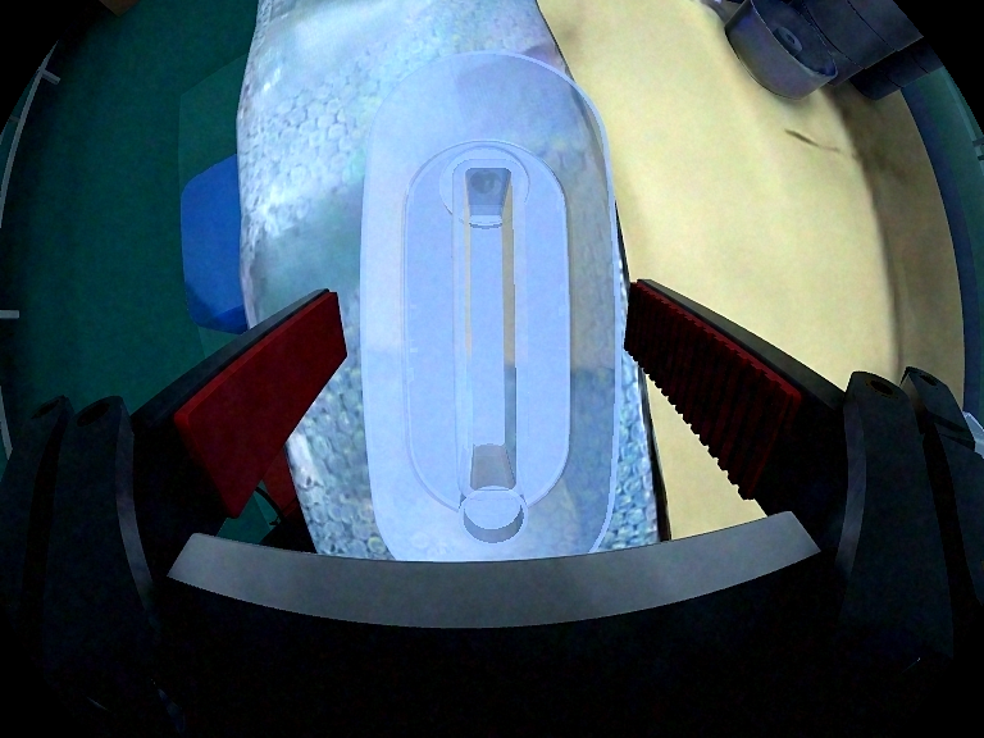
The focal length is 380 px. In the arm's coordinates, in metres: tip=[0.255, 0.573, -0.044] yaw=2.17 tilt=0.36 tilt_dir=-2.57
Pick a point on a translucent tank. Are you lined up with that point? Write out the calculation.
Translucent tank: pixel (472, 346)
Going straight down, the gripper lands at: (483, 309)
Gap right in the image ≈ -0.005 m
Gap up in the image ≈ -0.014 m
Image right, in the arm's axes = (cos(yaw), sin(yaw)) = (cos(2.17), sin(2.17)) = (-0.564, 0.826)
Image up, in the arm's axes = (-sin(yaw), cos(yaw)) = (-0.826, -0.564)
Move = gap right × image right + gap up × image up = -0.005 × (-0.564, 0.826) + (-0.014) × (-0.826, -0.564) = (0.014, 0.004) m
New position = tip + move = (0.255, 0.573) + (0.014, 0.004) = (0.269, 0.577) m
Distance to move = √(0.014² + 0.004²) = 0.015 m
Lined up (within 0.02 m)? 0.015 < 0.02, so yes
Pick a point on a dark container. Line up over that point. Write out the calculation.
Dark container: pixel (760, 48)
Going straight down, the gripper lands at: (483, 309)
Gap right in the image ≈ 0.196 m
Gap up in the image ≈ 0.195 m
Image right, in the arm's axes = (cos(yaw), sin(yaw)) = (cos(2.17), sin(2.17)) = (-0.564, 0.826)
Image up, in the arm's axes = (-sin(yaw), cos(yaw)) = (-0.826, -0.564)
Move = gap right × image right + gap up × image up = 0.196 × (-0.564, 0.826) + 0.195 × (-0.826, -0.564) = (-0.272, 0.052) m
New position = tip + move = (0.255, 0.573) + (-0.272, 0.052) = (-0.017, 0.625) m
Distance to move = √((-0.272)² + 0.052²) = 0.277 m
Lined up before moving (within 0.02 m)? 0.277 ≥ 0.02, so no
